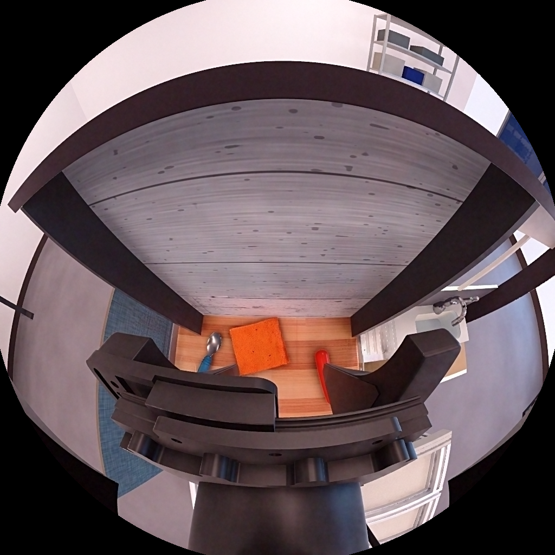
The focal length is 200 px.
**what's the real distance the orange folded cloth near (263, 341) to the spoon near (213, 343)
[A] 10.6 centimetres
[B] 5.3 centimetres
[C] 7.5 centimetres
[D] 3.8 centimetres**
A

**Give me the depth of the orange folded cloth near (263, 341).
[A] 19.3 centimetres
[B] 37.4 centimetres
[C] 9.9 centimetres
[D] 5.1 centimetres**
B

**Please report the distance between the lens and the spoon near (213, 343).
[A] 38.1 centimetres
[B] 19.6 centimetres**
A

